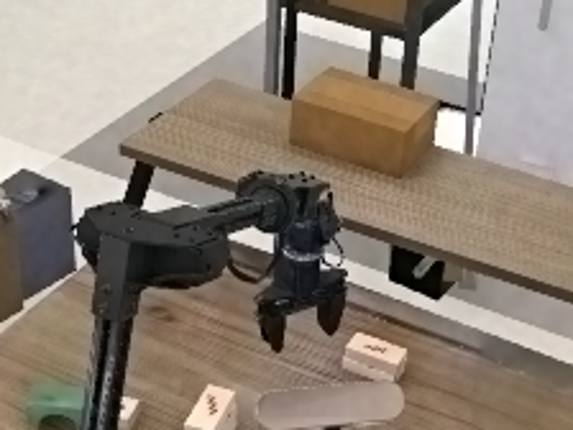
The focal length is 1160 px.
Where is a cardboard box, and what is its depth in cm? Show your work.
Pixel: (321, 124)
Opposite edges: (292, 100), (434, 143)
Size in the image = √((434 - 292)² + (143 - 100)²) = 148 px
Actual size ≈ 17.7 cm
Depth = focal length × actual size / size in the image = 1160 × 17.7 / 148 = 138.7 cm
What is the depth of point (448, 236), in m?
1.25
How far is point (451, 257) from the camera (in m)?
1.22
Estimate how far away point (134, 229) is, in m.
0.81
